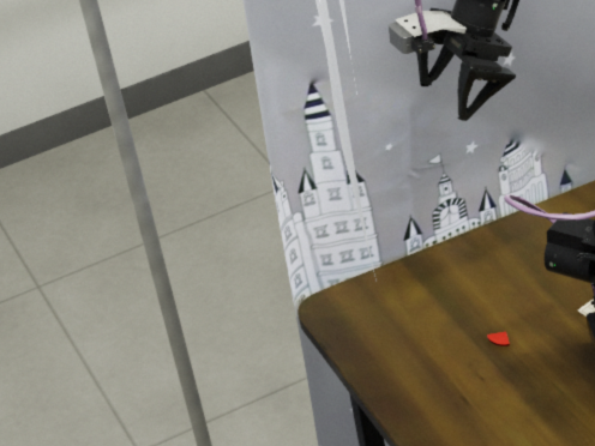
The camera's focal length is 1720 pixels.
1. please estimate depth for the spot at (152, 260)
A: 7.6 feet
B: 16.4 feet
A
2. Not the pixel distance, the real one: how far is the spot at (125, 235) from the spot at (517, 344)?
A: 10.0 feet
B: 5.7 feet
B
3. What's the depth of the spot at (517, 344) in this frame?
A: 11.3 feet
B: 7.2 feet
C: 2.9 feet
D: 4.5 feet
B
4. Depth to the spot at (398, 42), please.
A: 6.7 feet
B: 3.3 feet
A
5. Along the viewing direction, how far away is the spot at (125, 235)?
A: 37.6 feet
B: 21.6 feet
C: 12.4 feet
C
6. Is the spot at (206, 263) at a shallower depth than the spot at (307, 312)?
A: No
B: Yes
A
